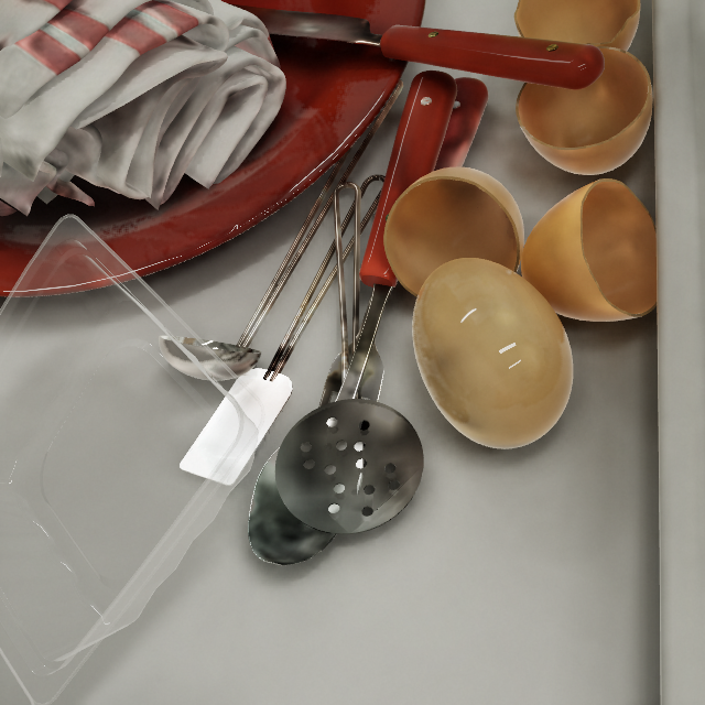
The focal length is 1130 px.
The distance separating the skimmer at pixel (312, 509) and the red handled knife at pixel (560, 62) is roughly 6 inches.
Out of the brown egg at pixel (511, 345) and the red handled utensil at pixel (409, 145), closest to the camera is the brown egg.
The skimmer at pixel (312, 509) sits 14 inches from the camera.
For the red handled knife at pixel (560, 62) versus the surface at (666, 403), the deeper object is the red handled knife at pixel (560, 62).
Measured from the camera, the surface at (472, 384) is 13 inches away.
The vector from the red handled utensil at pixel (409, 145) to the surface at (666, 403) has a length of 6 inches.
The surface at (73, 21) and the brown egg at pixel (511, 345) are 7 inches apart.
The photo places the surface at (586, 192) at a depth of 13 inches.
